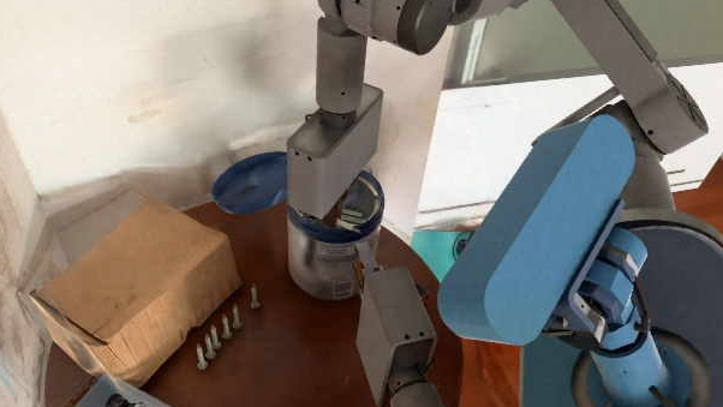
Depth comparison of the point at x=563, y=133 and the brown cardboard box at x=112, y=303: the farther is the brown cardboard box at x=112, y=303.
Out of the point at x=573, y=179 and the clear plastic washer box at x=47, y=363, the one further from the camera is the clear plastic washer box at x=47, y=363.
Taking depth into account, the point at x=573, y=179 and the point at x=556, y=245 are 0.040 m apart.
Looking at the point at x=719, y=237 and the point at x=556, y=245, the camera sits closer to the point at x=556, y=245.
The point at x=662, y=114 appears at a camera distance of 0.661 m.
The distance between the lens and the point at x=338, y=240 is 0.775 m.
The distance of the brown cardboard box at x=112, y=303 from the clear plastic washer box at x=47, y=363 is about 0.100 m.
The point at x=338, y=261 sits 0.808 m from the camera.
